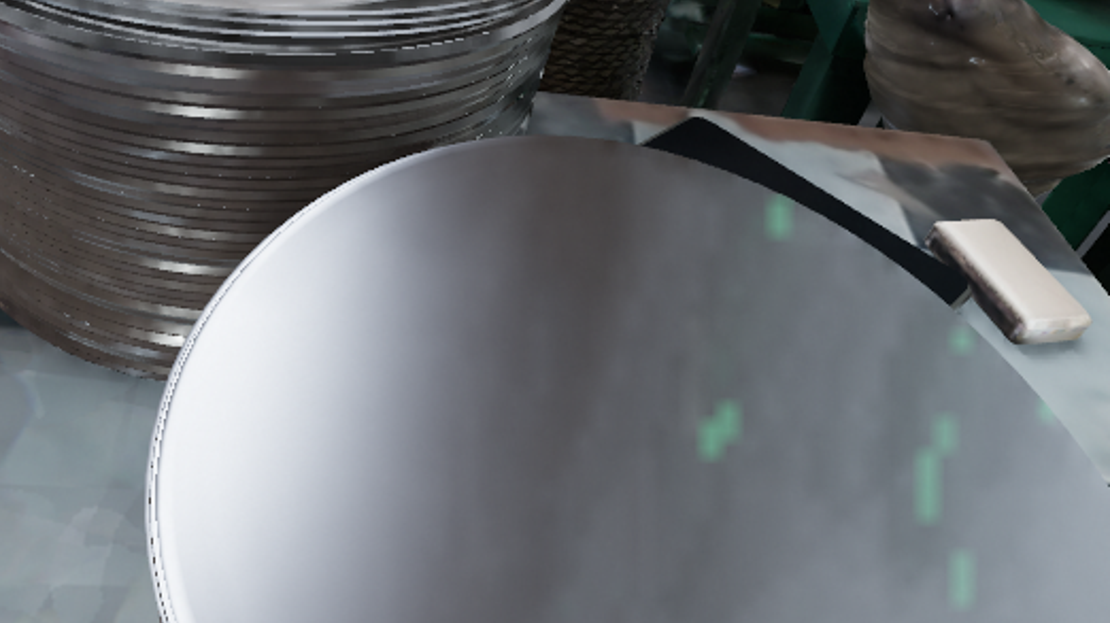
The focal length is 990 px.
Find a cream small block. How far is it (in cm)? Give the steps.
Pixel: (1023, 290)
Edge pixels: (947, 221), (1061, 339)
Size in pixels = √((1061 − 947)² + (339 − 221)²) = 164 px
Real size ≈ 7.8 cm
Depth = focal length × real size / size in pixels = 990 × 7.8 / 164 = 47.1 cm
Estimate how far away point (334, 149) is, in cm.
29.7
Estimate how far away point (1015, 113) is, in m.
0.691
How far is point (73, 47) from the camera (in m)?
0.271
